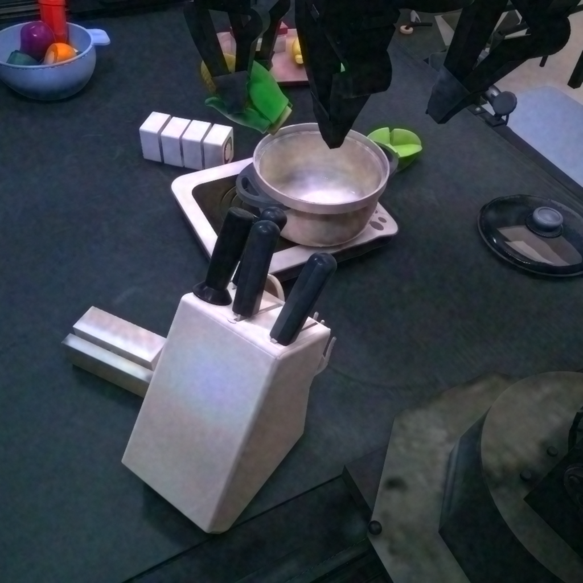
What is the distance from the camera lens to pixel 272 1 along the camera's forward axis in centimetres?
91.1

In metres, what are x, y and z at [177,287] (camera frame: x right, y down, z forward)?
(-0.100, -0.003, 0.491)

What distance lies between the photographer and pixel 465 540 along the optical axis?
30.3 centimetres

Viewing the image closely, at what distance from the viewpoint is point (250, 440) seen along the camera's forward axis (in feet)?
0.999

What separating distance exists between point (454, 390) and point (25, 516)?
29.6 cm

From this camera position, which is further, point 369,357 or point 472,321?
point 472,321

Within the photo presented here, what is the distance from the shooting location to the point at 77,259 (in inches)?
19.92

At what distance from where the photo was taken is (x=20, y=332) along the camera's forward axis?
449 mm

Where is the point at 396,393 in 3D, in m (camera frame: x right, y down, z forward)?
(0.081, 0.078, 0.432)

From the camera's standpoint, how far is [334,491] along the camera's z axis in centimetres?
37.9

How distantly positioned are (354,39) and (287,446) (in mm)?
261

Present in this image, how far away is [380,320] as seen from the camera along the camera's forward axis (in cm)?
47.9

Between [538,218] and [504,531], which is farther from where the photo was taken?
[538,218]

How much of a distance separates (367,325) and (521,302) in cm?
14.7

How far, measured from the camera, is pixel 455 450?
1.136ft

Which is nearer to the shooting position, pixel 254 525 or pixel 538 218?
pixel 254 525

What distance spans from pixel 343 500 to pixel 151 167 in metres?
0.400
